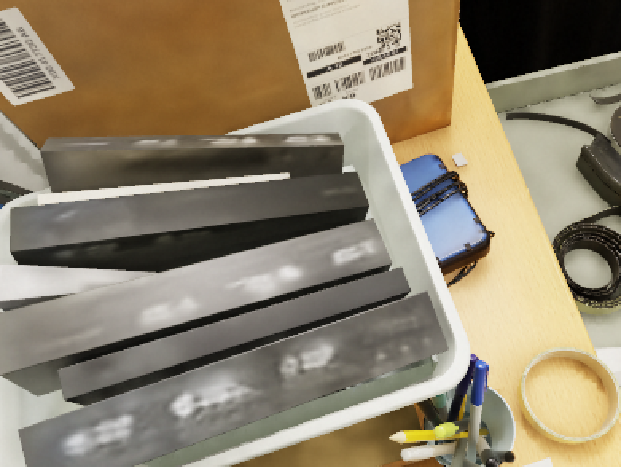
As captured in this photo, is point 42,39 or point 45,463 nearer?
point 45,463

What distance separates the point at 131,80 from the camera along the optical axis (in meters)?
0.47

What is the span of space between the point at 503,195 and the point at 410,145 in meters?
0.12

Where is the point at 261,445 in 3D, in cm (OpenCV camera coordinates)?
(-3.1, 13.8, 36.1)

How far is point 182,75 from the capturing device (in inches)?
18.96

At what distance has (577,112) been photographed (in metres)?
0.79

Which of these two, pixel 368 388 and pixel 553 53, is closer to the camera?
pixel 368 388

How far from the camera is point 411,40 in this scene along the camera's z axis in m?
0.51

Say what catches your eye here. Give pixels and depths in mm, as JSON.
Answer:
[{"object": "dark grey box", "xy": [327, 353], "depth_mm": 363}]

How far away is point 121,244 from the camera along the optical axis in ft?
1.33

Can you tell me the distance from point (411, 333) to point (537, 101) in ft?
1.91

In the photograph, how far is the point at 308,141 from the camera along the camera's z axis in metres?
0.47

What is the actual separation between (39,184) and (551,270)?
1126 millimetres

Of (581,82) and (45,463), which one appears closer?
(45,463)

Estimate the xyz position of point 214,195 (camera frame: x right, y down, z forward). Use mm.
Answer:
(-70, -28, 428)

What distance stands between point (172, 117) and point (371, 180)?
188 millimetres

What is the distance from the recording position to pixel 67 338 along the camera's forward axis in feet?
1.20

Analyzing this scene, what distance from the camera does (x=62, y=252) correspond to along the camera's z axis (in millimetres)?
399
